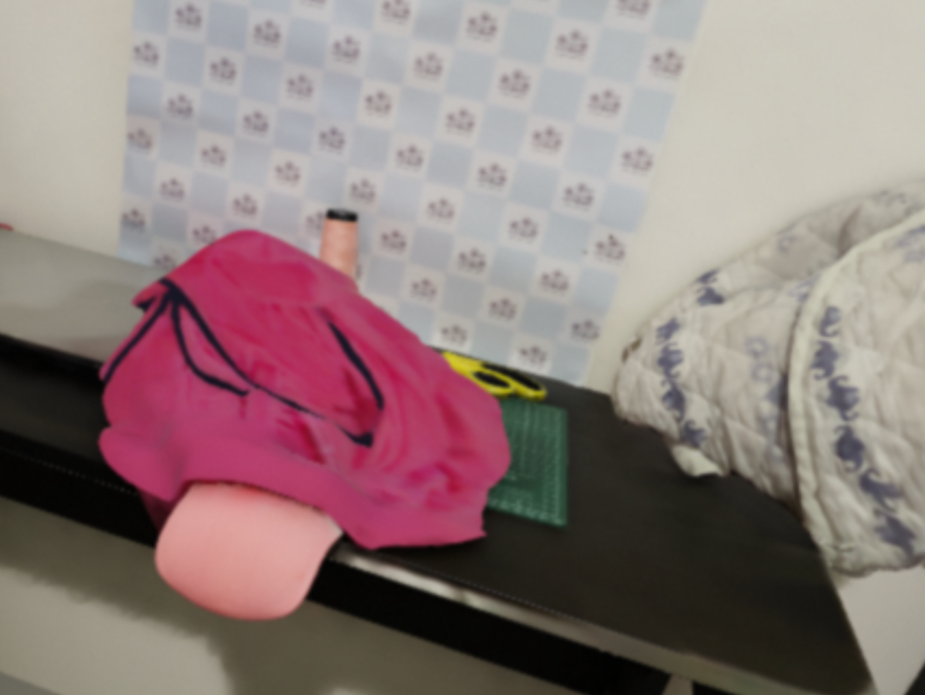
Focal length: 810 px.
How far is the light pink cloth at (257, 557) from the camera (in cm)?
51.1
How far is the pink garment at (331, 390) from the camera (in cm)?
63.9
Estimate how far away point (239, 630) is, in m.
1.143
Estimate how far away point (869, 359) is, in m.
0.600
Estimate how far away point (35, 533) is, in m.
1.178
